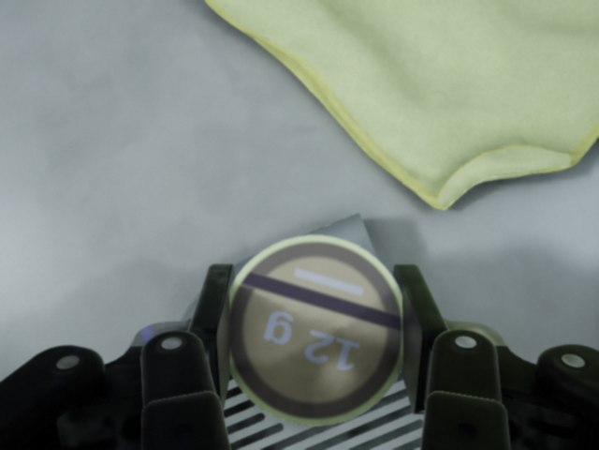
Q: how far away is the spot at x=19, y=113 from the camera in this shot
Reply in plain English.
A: In camera coordinates, the spot at x=19, y=113 has a depth of 24.4 cm.
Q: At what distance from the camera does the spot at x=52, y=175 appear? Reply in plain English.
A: The range from the camera to the spot at x=52, y=175 is 24.3 cm.
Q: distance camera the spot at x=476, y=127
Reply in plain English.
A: The distance from the camera to the spot at x=476, y=127 is 23.1 cm.
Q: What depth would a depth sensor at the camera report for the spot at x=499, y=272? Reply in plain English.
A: The spot at x=499, y=272 is at a depth of 24.1 cm.
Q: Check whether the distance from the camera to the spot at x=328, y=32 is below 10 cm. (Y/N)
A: N
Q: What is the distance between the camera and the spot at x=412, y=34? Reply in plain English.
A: Relative to the camera, the spot at x=412, y=34 sits at a depth of 24.0 cm.
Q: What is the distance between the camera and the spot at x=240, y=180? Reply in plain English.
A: From the viewpoint of this photo, the spot at x=240, y=180 is 24.3 cm away.
